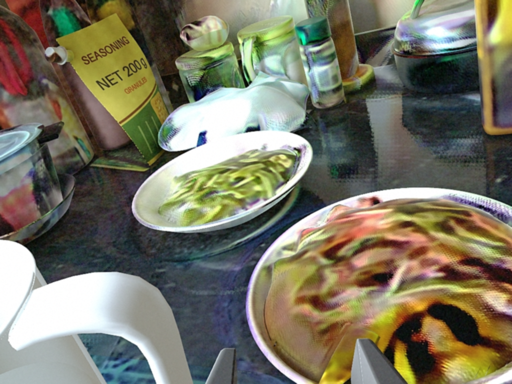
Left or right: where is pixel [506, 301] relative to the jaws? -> Right
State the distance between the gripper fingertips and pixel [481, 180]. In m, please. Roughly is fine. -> 0.32 meters
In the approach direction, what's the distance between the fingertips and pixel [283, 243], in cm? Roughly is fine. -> 19 centimeters
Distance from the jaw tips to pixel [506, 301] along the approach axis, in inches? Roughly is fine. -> 3 inches
